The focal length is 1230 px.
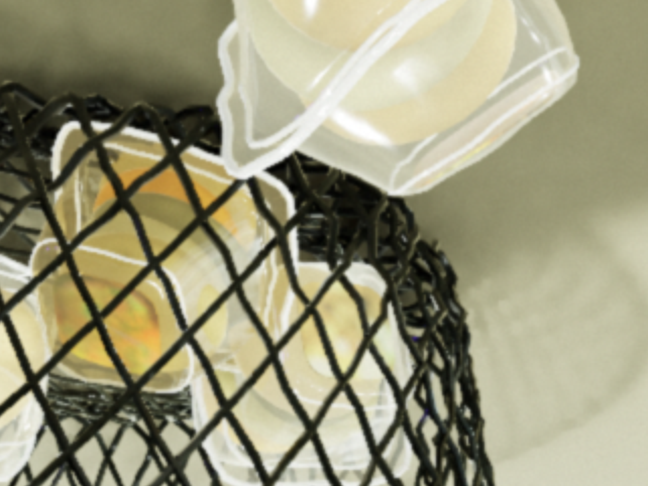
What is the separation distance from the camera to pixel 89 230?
0.16 m

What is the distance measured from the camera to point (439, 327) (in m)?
0.23

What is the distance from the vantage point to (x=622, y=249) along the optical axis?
21.8 centimetres

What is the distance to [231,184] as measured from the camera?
174mm

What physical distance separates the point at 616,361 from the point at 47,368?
0.483 ft

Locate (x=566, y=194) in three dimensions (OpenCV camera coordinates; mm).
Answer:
(40, -8, 203)

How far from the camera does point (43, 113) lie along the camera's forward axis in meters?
0.17

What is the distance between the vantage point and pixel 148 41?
0.17 m

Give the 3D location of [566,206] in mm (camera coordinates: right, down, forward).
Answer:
(41, -6, 206)

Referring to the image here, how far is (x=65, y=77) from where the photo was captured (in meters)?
0.18

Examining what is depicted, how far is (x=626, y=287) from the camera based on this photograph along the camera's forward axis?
231 millimetres

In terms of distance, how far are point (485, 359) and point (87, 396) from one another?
0.09m
